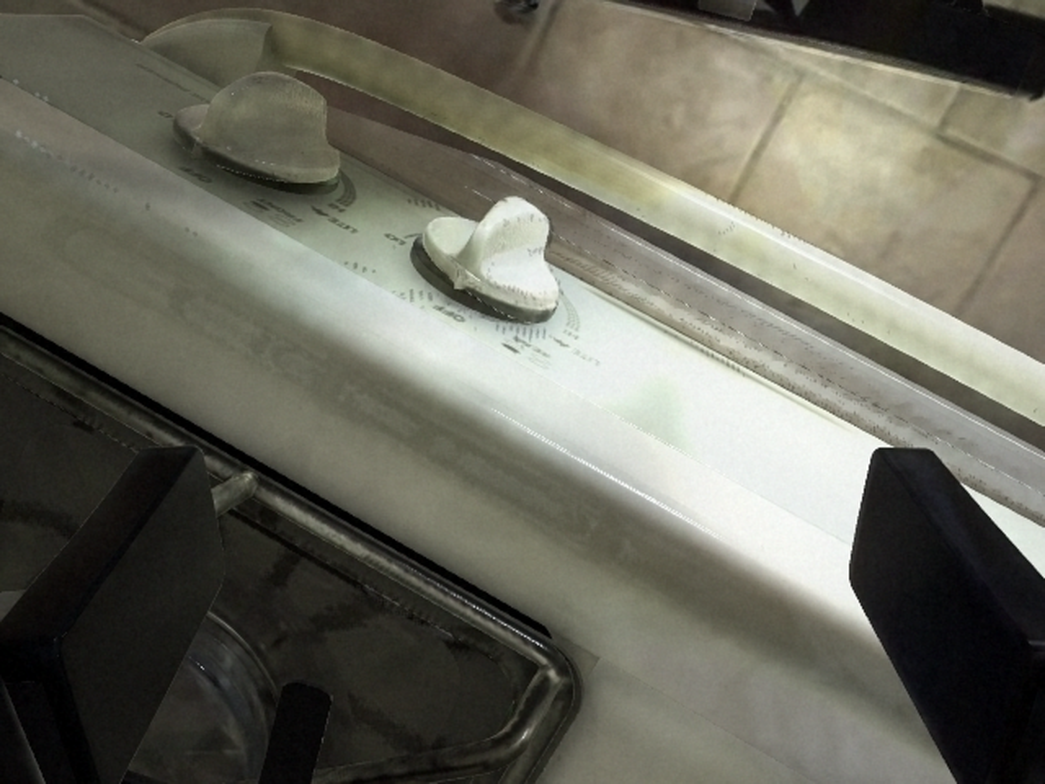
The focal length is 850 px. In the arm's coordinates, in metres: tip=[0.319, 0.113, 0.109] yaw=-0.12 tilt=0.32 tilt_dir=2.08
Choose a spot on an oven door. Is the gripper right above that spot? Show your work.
Oven door: at (216, 41)
Where the gripper would land: (626, 322)
Error right in the image ≈ -0.167 m
Error up in the image ≈ 0.105 m
Image right, in the arm's axes = (cos(yaw), sin(yaw)) = (cos(-0.12), sin(-0.12)) = (0.993, -0.120)
Image up, in the arm's axes = (-sin(yaw), cos(yaw)) = (0.120, 0.993)
Move = error right · image right + error up · image up = -0.167 · (0.993, -0.120) + 0.105 · (0.120, 0.993) = (-0.153, 0.124) m
Target = tip + move = (0.319, 0.113) + (-0.153, 0.124) = (0.166, 0.237) m
Distance to move = √((-0.153)² + 0.124²) = 0.197 m
Lined up (within 0.02 m)? 0.197 ≥ 0.02, so no
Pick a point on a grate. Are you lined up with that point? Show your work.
Grate: at (542, 693)
Where the gripper would land: (626, 322)
Error right in the image ≈ -0.011 m
Error up in the image ≈ -0.083 m
Image right, in the arm's axes = (cos(yaw), sin(yaw)) = (cos(-0.12), sin(-0.12)) = (0.993, -0.120)
Image up, in the arm's axes = (-sin(yaw), cos(yaw)) = (0.120, 0.993)
Move = error right · image right + error up · image up = -0.011 · (0.993, -0.120) + (-0.083) · (0.120, 0.993) = (-0.021, -0.081) m
Target = tip + move = (0.319, 0.113) + (-0.021, -0.081) = (0.298, 0.032) m
Distance to move = √((-0.021)² + (-0.081)²) = 0.084 m
Lined up (within 0.02 m)? 0.084 ≥ 0.02, so no
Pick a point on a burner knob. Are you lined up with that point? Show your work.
Burner knob: at (252, 115)
Where the gripper would land: (626, 322)
Error right in the image ≈ -0.115 m
Error up in the image ≈ 0.068 m
Image right, in the arm's axes = (cos(yaw), sin(yaw)) = (cos(-0.12), sin(-0.12)) = (0.993, -0.120)
Image up, in the arm's axes = (-sin(yaw), cos(yaw)) = (0.120, 0.993)
Move = error right · image right + error up · image up = -0.115 · (0.993, -0.120) + 0.068 · (0.120, 0.993) = (-0.106, 0.081) m
Target = tip + move = (0.319, 0.113) + (-0.106, 0.081) = (0.213, 0.194) m
Distance to move = √((-0.106)² + 0.081²) = 0.133 m
Lined up (within 0.02 m)? 0.133 ≥ 0.02, so no
